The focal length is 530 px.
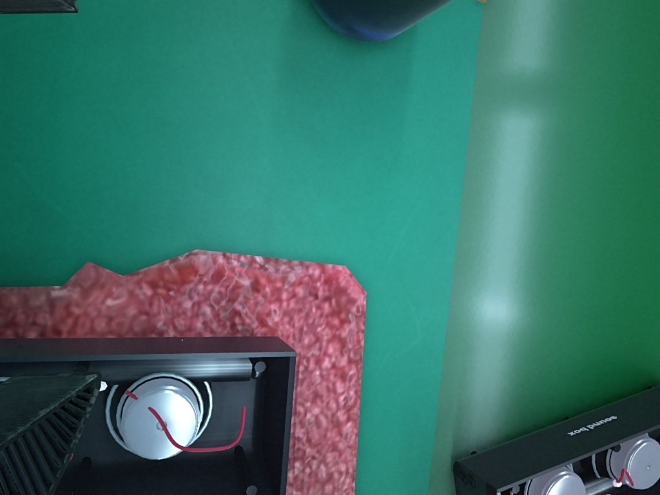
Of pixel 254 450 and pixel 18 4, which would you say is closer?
pixel 18 4

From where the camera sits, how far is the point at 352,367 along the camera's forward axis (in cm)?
37.6

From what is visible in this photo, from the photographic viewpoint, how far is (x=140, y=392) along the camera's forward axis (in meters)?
0.294

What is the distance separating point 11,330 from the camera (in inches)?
11.98

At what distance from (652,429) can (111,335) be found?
39.0cm

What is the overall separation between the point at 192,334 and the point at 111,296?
0.054 metres

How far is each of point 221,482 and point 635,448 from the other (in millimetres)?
325

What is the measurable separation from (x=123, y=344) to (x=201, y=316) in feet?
0.187

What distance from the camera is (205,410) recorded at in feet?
1.071

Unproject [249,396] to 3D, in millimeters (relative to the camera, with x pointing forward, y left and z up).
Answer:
(350, 53, -98)

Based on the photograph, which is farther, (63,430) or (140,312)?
(140,312)

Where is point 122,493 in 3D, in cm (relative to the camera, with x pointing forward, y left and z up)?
(29.9, 11.6, -13.8)

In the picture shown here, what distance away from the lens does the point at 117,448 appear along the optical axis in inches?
12.84

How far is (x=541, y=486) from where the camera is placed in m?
0.402

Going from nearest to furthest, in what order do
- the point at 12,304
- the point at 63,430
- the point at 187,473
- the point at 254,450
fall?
the point at 63,430 < the point at 12,304 < the point at 187,473 < the point at 254,450

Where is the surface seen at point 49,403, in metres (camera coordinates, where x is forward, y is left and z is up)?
(0.140, 0.073, -0.041)

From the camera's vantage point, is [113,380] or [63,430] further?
[113,380]

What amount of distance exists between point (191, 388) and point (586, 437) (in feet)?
0.967

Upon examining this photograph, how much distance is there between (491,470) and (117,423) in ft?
0.842

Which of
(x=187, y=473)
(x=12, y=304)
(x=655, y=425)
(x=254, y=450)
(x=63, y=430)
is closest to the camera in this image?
(x=63, y=430)

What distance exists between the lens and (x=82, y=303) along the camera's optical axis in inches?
12.39

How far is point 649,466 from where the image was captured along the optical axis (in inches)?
16.85

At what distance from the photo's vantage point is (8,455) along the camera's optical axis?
12.3cm
